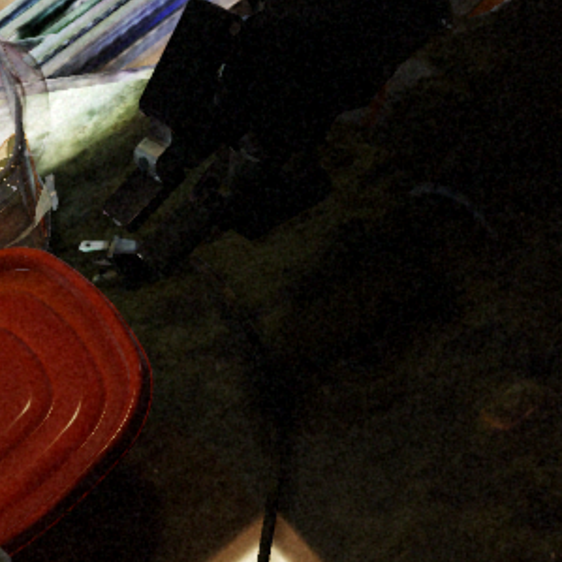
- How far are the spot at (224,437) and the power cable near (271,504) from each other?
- Around 2.0in
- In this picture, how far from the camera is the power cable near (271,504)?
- Around 22.6in
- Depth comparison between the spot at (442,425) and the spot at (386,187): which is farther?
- The spot at (386,187)
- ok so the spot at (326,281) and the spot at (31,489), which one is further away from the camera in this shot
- The spot at (326,281)
